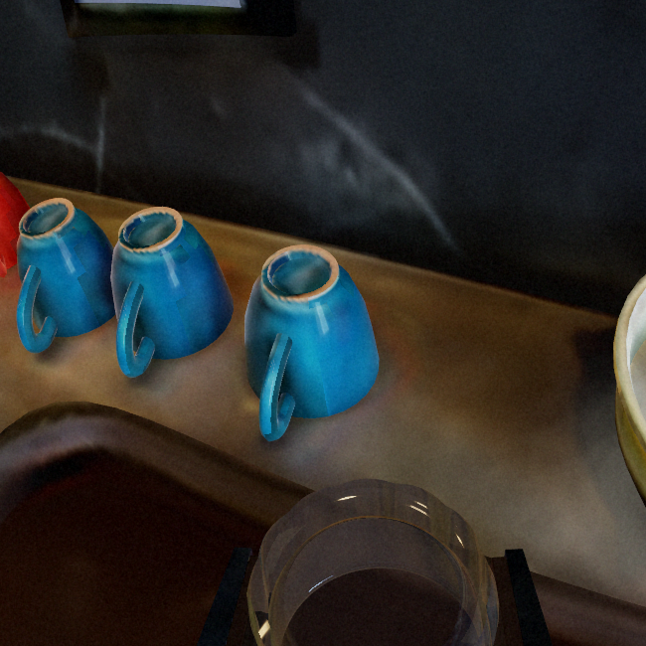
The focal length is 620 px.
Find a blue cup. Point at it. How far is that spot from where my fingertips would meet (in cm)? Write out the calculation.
Where the fingertips would meet: at (378, 581), depth ≈ 12.5 cm
Blue cup: at (293, 309), depth ≈ 24.5 cm
Ahead = object depth - fingertip depth = 24.5 - 12.5 = 12.0 cm
Right of the fingertips ≈ -3.8 cm
Down from the fingertips ≈ -6.1 cm
Total distance = √(ahead² + right² + down²) = √(12.0² + (-3.8)² + (-6.1)²) = 14.0 cm
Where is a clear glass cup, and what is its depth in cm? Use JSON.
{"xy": [372, 582], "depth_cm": 9.4}
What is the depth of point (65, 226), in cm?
28.0
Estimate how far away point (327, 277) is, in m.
0.256
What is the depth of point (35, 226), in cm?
28.6
